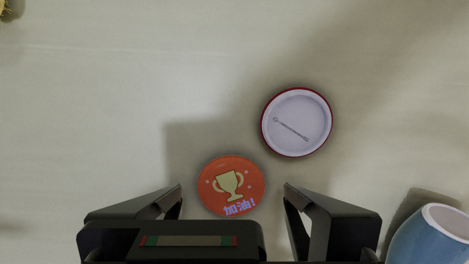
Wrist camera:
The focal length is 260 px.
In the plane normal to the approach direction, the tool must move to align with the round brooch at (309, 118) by 5 cm to the right and 5 cm up.
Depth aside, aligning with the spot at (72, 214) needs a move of 13 cm to the left and 3 cm down.
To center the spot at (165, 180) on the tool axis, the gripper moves 5 cm to the left and 0 cm up.
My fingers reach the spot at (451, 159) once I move 16 cm to the right, 2 cm up and 2 cm forward.
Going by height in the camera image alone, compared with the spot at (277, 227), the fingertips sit higher.
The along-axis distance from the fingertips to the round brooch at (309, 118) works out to 1 cm.
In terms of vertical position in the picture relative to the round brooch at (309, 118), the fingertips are further down.
